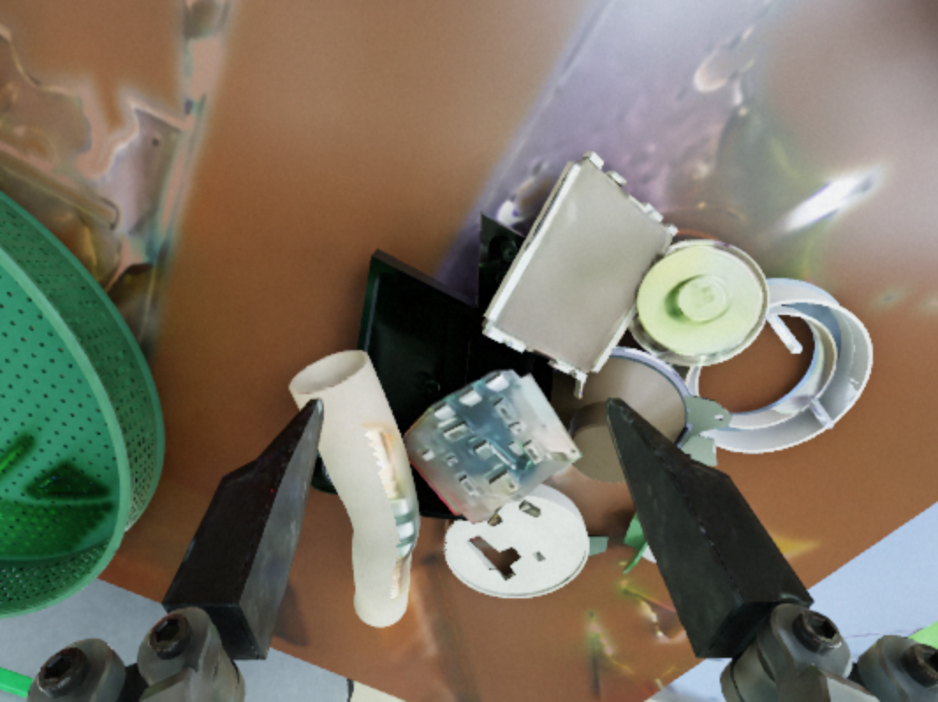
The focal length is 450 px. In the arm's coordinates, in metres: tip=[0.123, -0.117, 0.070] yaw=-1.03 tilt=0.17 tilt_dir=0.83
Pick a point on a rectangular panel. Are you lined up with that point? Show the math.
Rectangular panel: pixel (590, 257)
Where the gripper would land: (461, 311)
Error right in the picture ≈ 0.050 m
Error up in the picture ≈ 0.025 m
Picture right, in the arm's axes = (cos(yaw), sin(yaw)) = (cos(-1.03), sin(-1.03)) = (0.515, -0.857)
Picture up, in the arm's axes = (-sin(yaw), cos(yaw)) = (0.857, 0.515)
Move = error right × picture right + error up × picture up = 0.050 × (0.515, -0.857) + 0.025 × (0.857, 0.515) = (0.047, -0.030) m
Goal = tip + move = (0.123, -0.117) + (0.047, -0.030) = (0.170, -0.147) m
Length of the move = √(0.047² + (-0.030)²) = 0.056 m
Lined up (within 0.02 m)? 0.056 ≥ 0.02, so no
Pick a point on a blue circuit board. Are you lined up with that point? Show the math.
Blue circuit board: pixel (493, 444)
Where the gripper would land: (461, 311)
Error right in the picture ≈ 0.015 m
Error up in the picture ≈ -0.052 m
Picture right, in the arm's axes = (cos(yaw), sin(yaw)) = (cos(-1.03), sin(-1.03)) = (0.515, -0.857)
Picture up, in the arm's axes = (-sin(yaw), cos(yaw)) = (0.857, 0.515)
Move = error right × picture right + error up × picture up = 0.015 × (0.515, -0.857) + (-0.052) × (0.857, 0.515) = (-0.037, -0.040) m
Goal = tip + move = (0.123, -0.117) + (-0.037, -0.040) = (0.086, -0.157) m
Length of the move = √((-0.037)² + (-0.040)²) = 0.054 m
Lined up (within 0.02 m)? 0.054 ≥ 0.02, so no
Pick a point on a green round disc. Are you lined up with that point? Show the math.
Green round disc: pixel (713, 324)
Where the gripper would land: (461, 311)
Error right in the picture ≈ 0.100 m
Error up in the picture ≈ -0.001 m
Picture right, in the arm's axes = (cos(yaw), sin(yaw)) = (cos(-1.03), sin(-1.03)) = (0.515, -0.857)
Picture up, in the arm's axes = (-sin(yaw), cos(yaw)) = (0.857, 0.515)
Move = error right × picture right + error up × picture up = 0.100 × (0.515, -0.857) + (-0.001) × (0.857, 0.515) = (0.051, -0.086) m
Goal = tip + move = (0.123, -0.117) + (0.051, -0.086) = (0.174, -0.203) m
Length of the move = √(0.051² + (-0.086)²) = 0.100 m
Lined up (within 0.02 m)? 0.100 ≥ 0.02, so no
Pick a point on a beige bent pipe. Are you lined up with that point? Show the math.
Beige bent pipe: pixel (373, 433)
Where the gripper would land: (461, 311)
Error right in the picture ≈ -0.032 m
Error up in the picture ≈ -0.033 m
Picture right, in the arm's axes = (cos(yaw), sin(yaw)) = (cos(-1.03), sin(-1.03)) = (0.515, -0.857)
Picture up, in the arm's axes = (-sin(yaw), cos(yaw)) = (0.857, 0.515)
Move = error right × picture right + error up × picture up = -0.032 × (0.515, -0.857) + (-0.033) × (0.857, 0.515) = (-0.045, 0.010) m
Goal = tip + move = (0.123, -0.117) + (-0.045, 0.010) = (0.078, -0.107) m
Length of the move = √((-0.045)² + 0.010²) = 0.046 m
Lined up (within 0.02 m)? 0.046 ≥ 0.02, so no
